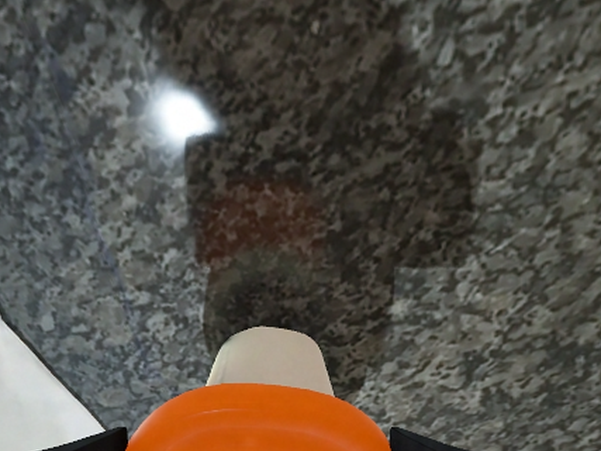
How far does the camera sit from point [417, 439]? About 126 millimeters.
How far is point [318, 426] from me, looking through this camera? About 133 millimeters.
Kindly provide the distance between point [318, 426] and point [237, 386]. About 27 millimeters.
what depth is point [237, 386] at About 136 millimeters.
